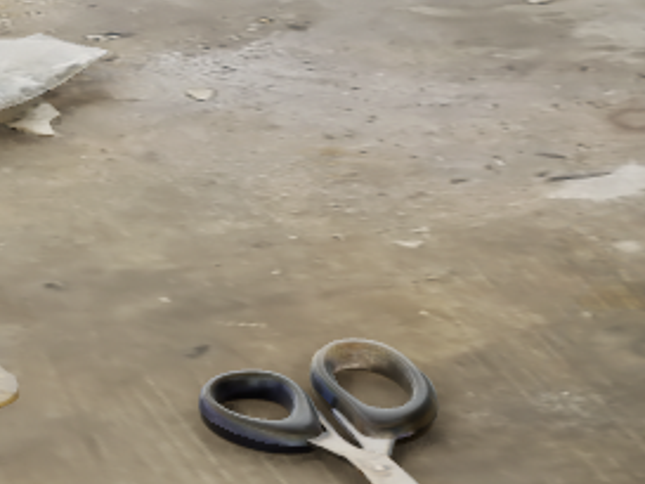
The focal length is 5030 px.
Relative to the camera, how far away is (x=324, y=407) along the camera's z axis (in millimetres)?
1505

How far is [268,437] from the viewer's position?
1469mm

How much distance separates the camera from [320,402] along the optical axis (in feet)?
4.95

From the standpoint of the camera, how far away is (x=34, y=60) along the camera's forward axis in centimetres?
180.1

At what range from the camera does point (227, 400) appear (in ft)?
4.95

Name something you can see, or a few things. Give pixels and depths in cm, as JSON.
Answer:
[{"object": "whitish-grey scrap", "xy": [12, 64], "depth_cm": 179.4}, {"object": "scissors", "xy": [360, 419], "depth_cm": 147.9}]

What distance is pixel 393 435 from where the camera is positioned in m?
1.47
